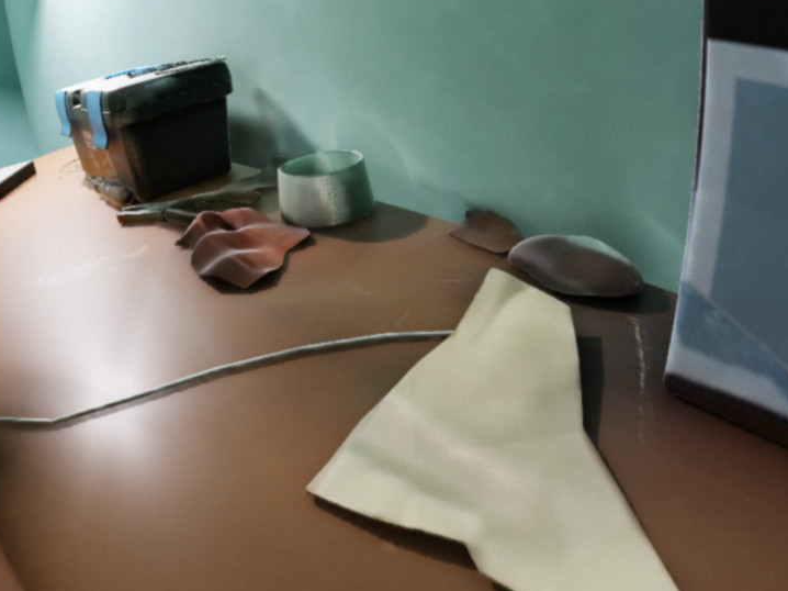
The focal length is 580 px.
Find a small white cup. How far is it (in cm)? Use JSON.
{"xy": [316, 179], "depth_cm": 33.3}
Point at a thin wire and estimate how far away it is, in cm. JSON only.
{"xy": [442, 334], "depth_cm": 23.3}
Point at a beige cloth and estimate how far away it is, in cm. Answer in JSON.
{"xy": [472, 412], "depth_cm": 18.9}
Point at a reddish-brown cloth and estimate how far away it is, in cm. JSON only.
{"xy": [248, 259], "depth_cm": 30.3}
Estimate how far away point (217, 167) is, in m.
0.470
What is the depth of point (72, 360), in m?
0.241
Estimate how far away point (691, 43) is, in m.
0.207
